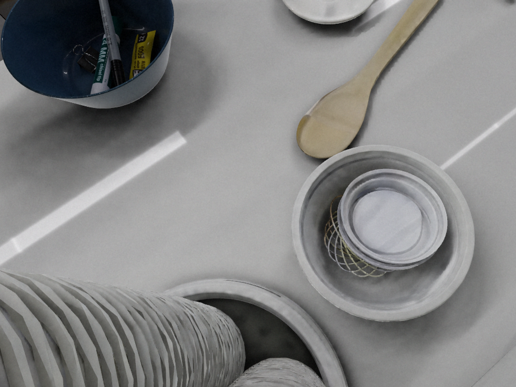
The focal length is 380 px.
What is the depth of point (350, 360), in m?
0.34
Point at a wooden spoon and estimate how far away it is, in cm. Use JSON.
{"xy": [333, 125], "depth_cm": 41.2}
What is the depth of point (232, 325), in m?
0.33
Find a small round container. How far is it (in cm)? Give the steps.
Pixel: (379, 235)
Edge pixels: (341, 216), (446, 216)
Apparent size = 446 − 341 = 105 px
Real size ≈ 9.1 cm
Depth = focal length × real size / apparent size = 380 × 9.1 / 105 = 32.9 cm
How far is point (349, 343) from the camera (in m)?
0.34
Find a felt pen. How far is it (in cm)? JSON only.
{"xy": [103, 4], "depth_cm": 43.1}
